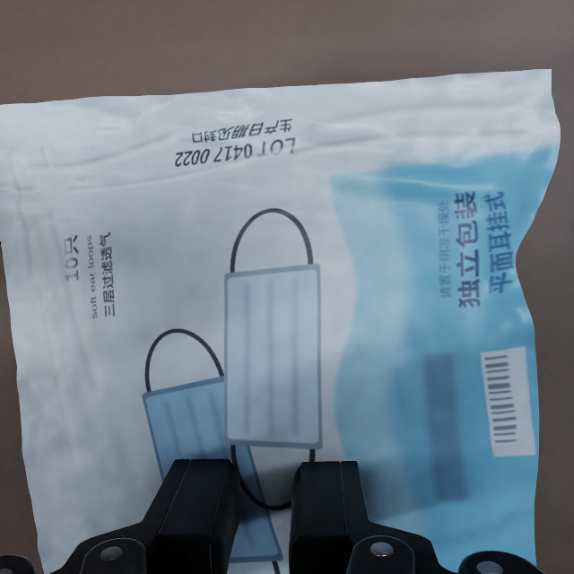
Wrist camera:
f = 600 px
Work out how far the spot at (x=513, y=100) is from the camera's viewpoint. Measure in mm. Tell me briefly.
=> Looks like 147 mm.
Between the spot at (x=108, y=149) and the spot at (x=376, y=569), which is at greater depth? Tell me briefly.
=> I think the spot at (x=108, y=149).
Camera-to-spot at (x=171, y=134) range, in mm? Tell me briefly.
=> About 152 mm.
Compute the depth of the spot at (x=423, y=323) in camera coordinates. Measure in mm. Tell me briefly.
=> Somewhere near 154 mm.
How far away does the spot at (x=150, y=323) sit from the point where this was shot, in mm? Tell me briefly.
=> Its depth is about 158 mm.
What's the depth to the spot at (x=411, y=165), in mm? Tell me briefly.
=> Around 149 mm.
